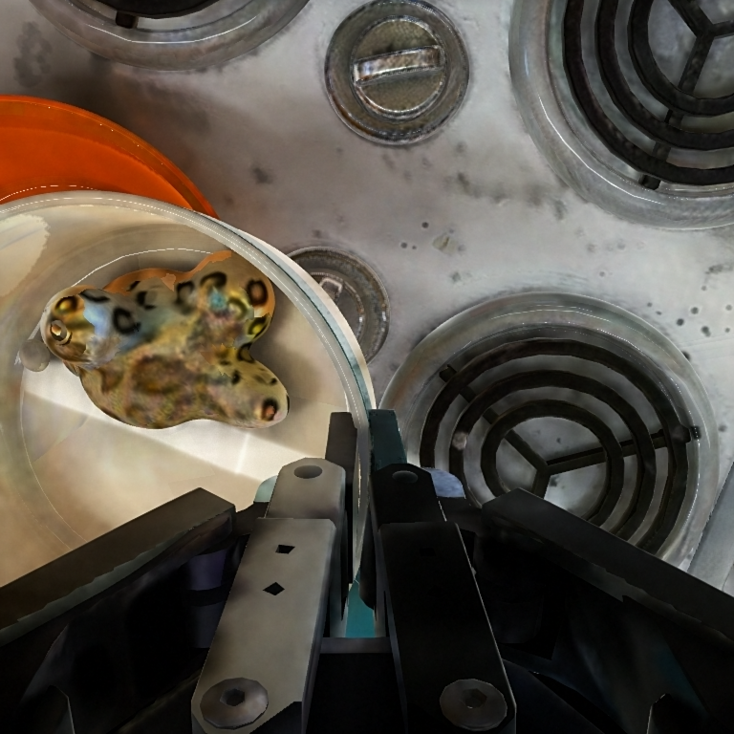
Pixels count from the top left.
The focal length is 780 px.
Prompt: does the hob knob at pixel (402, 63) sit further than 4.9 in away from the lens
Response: Yes.

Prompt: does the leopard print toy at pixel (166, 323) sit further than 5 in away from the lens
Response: Yes.

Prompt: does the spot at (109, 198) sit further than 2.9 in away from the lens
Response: Yes.

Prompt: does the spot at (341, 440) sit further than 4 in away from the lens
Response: Yes.

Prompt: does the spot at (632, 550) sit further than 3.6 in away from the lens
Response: Yes.

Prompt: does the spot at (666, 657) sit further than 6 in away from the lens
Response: No.

